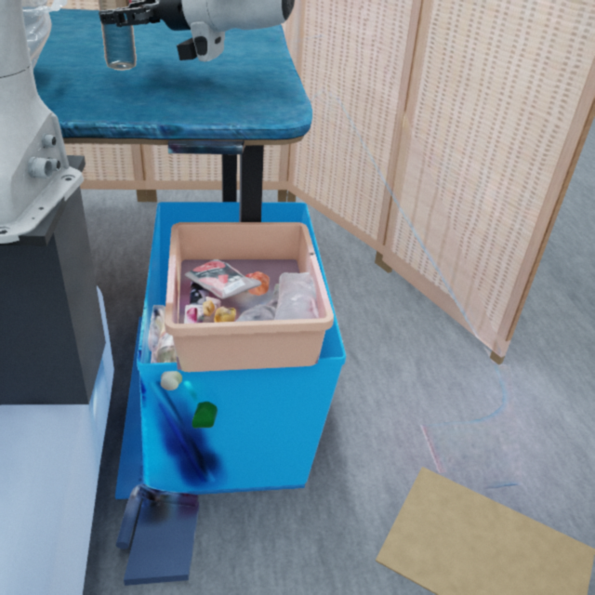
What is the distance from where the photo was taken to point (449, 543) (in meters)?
1.18

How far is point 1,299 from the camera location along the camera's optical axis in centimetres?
79.5

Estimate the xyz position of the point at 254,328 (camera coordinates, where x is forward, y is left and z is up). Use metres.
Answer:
(0.953, 0.067, -0.049)

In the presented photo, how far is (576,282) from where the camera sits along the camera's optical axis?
76.10 inches

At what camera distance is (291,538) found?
1.17m

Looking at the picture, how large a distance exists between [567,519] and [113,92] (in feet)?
3.92

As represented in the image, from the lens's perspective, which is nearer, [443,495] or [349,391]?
[443,495]

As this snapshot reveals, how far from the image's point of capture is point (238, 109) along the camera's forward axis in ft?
3.34

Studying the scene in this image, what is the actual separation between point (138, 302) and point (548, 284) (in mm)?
1247

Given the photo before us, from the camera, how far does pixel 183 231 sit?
1.18m

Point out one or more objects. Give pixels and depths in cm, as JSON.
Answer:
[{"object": "peach storage crate", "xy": [296, 345], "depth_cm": 100.3}]

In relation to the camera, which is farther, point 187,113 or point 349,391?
point 349,391

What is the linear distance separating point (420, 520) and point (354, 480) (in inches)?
6.08

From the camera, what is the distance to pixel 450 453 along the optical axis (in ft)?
4.46

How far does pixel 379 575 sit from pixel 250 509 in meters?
0.28

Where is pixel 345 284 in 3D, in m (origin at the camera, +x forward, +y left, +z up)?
(1.841, -0.144, 0.041)

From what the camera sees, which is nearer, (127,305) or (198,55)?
(198,55)

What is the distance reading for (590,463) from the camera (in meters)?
1.36
